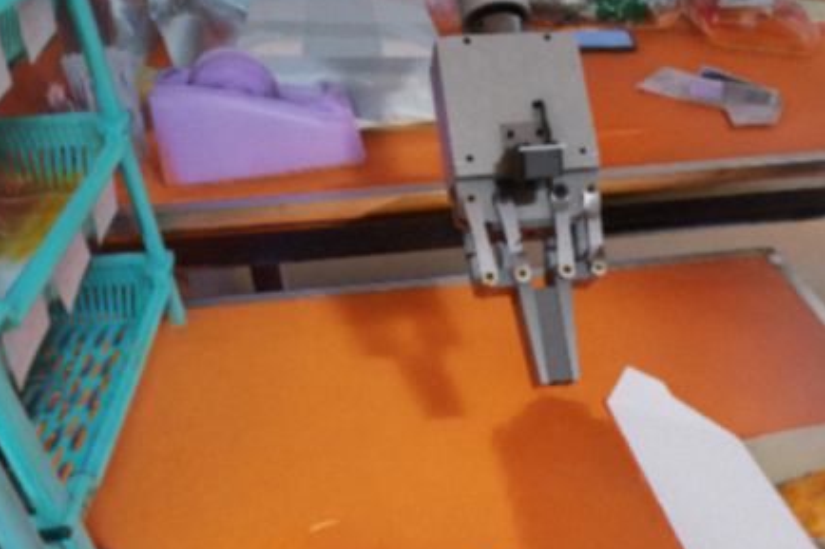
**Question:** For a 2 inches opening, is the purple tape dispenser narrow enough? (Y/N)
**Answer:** N.

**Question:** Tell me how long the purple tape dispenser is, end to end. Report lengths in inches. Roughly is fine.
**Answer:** 7 inches.

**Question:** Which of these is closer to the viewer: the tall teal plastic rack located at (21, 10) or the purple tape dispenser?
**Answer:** The tall teal plastic rack.

